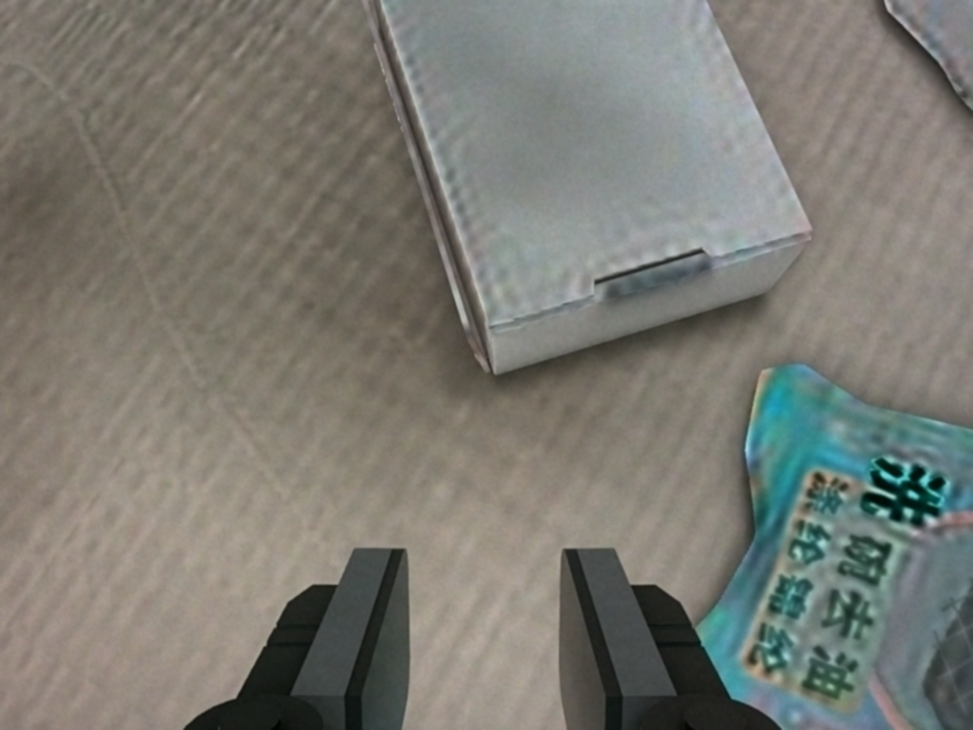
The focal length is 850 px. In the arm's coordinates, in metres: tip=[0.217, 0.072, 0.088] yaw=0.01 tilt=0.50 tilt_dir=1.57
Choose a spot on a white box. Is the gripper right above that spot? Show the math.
White box: at (537, 203)
Going straight down, the gripper lands at: (483, 636)
Gap right in the picture ≈ 0.015 m
Gap up in the picture ≈ 0.113 m
Picture right, in the arm's axes = (cos(yaw), sin(yaw)) = (cos(0.01), sin(0.01)) = (1.000, 0.010)
Picture up, in the arm's axes = (-sin(yaw), cos(yaw)) = (-0.010, 1.000)
Move = gap right × picture right + gap up × picture up = 0.015 × (1.000, 0.010) + 0.113 × (-0.010, 1.000) = (0.014, 0.113) m
Goal = tip + move = (0.217, 0.072) + (0.014, 0.113) = (0.231, 0.185) m
Length of the move = √(0.014² + 0.113²) = 0.114 m
Lined up (within 0.02 m)? 0.114 ≥ 0.02, so no
